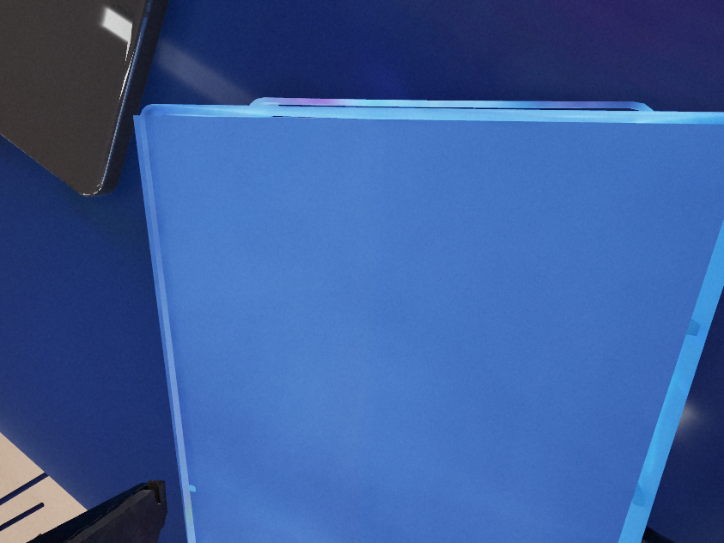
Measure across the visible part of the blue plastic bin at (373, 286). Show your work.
Physical size ≈ 8.8 cm
Opposite edges: (159, 323), (710, 323)
Size in pixels = 710 − 159 = 551 px
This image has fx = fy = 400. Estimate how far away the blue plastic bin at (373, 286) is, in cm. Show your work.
Depth = focal length × physical size / size in pixels = 400 × 8.8 / 551 = 6.4 cm
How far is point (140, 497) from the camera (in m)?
0.080
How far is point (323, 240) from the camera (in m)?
0.062
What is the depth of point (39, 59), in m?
0.120
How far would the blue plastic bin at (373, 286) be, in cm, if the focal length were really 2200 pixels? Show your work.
Depth = focal length × physical size / size in pixels = 2200 × 8.8 / 551 = 35.1 cm
